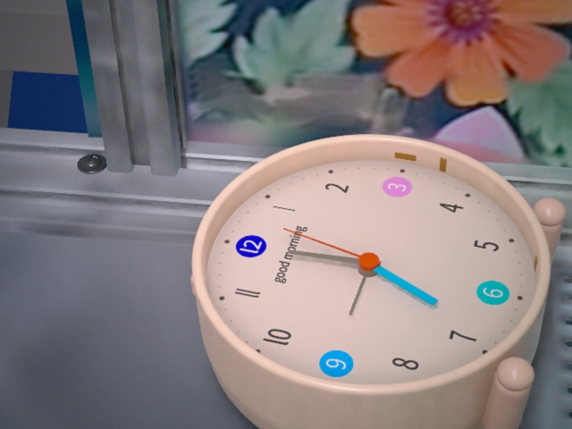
[request] What is the Euclidean distance between the beige round clock @ (308,292) and the surface at (415,400)?
a: 27 centimeters b: 6 centimeters c: 13 centimeters d: 3 centimeters
[reply] b
[request] How much more distant than the beige round clock @ (308,292) is the surface at (126,251)?
a: 4 centimeters b: 7 centimeters
[reply] b
[request] How far is the surface at (492,321) from me, looking through this camera?
a: 20 centimeters b: 75 centimeters c: 38 centimeters d: 146 centimeters
[reply] c
[request] Please tell me whether the surface at (246,220) or the surface at (415,400) is farther from the camera.
a: the surface at (415,400) b: the surface at (246,220)
[reply] b
[request] distance camera the surface at (402,312)
a: 39 centimeters b: 22 centimeters
[reply] a
